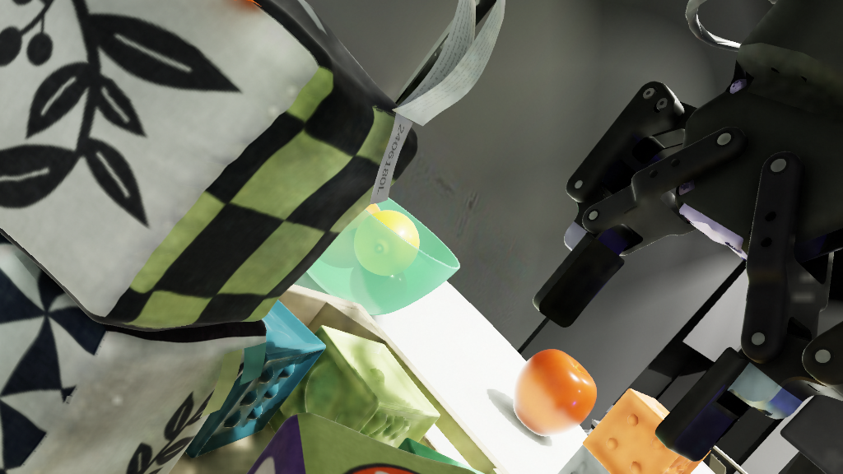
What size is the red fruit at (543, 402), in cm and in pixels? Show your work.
Actual span ≈ 7.9 cm
Edge pixels: (522, 423), (581, 365)
Apparent span = sqrt((581 - 522)^2 + (423 - 365)^2) = 83 px
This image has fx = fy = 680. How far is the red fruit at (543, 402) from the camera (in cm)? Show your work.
Distance = focal length * actual span / apparent span = 680 * 7.9 / 83 = 64.7 cm
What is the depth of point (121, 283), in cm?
14.1
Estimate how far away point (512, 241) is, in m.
2.19
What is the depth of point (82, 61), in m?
0.14
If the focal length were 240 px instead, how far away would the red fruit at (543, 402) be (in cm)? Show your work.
Distance = focal length * actual span / apparent span = 240 * 7.9 / 83 = 22.8 cm
